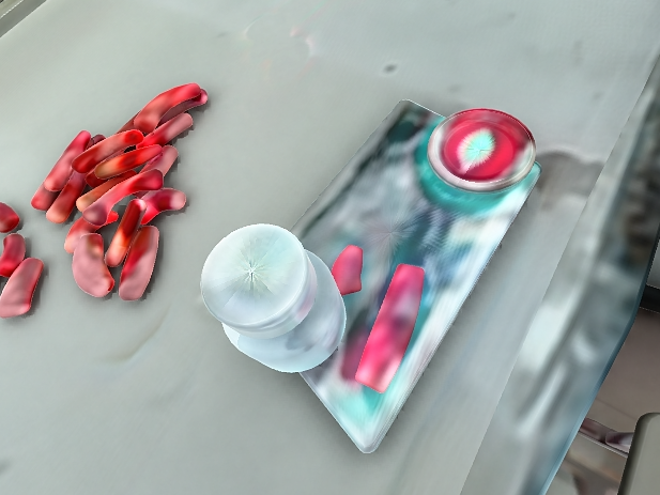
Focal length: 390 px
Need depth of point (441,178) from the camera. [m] 0.136
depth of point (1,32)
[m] 0.267
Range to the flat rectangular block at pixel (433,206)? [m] 0.133
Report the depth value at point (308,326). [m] 0.095
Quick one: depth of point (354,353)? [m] 0.116
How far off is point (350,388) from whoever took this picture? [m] 0.112
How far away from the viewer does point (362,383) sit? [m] 0.112
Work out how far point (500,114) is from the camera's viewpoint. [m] 0.141
